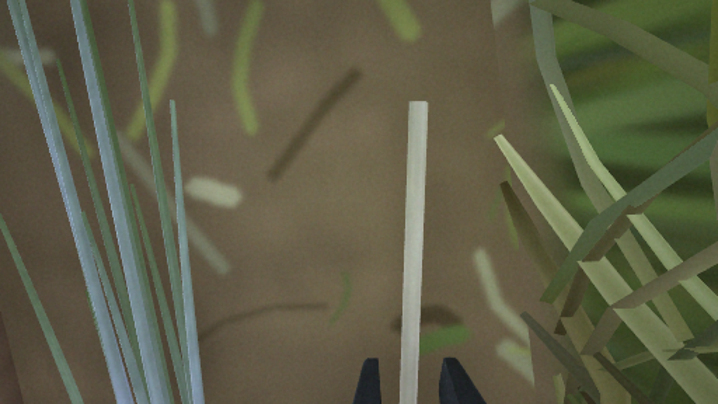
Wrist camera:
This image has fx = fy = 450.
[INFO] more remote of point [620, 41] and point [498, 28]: point [498, 28]
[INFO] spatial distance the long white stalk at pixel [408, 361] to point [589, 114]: 7.6cm
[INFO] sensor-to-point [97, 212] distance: 11.9cm
